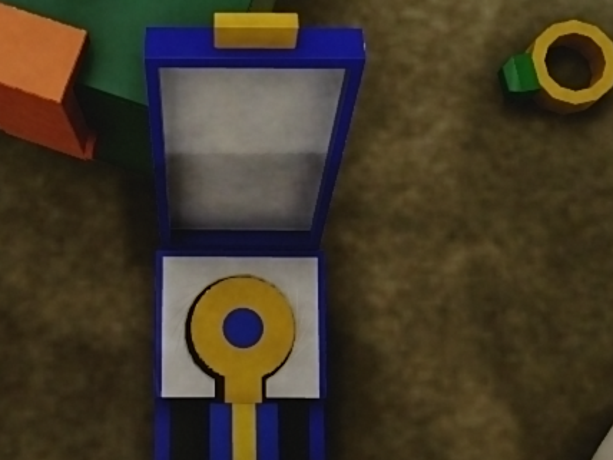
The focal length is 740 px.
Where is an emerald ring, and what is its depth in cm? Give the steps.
Location: (516, 75)
Edge pixels: (535, 40), (588, 107)
Apparent size = √((588 − 535)² + (107 − 40)²) = 85 px
Actual size ≈ 2.6 cm
Distance = focal length × actual size ÷ apparent size = 740 × 2.6 ÷ 85 = 22.6 cm
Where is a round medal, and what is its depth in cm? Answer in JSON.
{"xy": [247, 331], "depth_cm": 19.8}
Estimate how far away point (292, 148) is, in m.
0.173
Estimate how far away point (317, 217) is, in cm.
18.8
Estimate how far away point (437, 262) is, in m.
0.225
